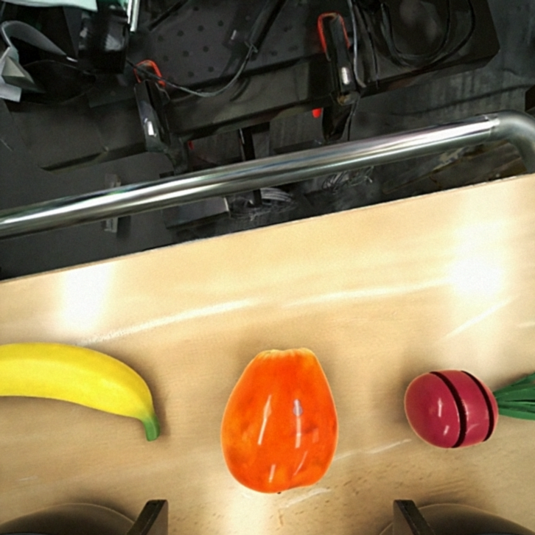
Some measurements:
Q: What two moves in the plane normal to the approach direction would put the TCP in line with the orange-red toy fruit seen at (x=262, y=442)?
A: 10 mm left; 5 mm up
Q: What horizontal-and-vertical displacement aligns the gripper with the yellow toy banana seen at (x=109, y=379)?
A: 116 mm left; 31 mm up
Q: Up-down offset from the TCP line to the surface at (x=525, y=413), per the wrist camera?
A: 3 mm up
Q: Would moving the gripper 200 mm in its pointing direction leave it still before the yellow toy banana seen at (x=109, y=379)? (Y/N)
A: N
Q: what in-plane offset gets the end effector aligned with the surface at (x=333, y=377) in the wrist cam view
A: 41 mm right; 23 mm up
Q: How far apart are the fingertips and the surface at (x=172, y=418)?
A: Approx. 146 mm
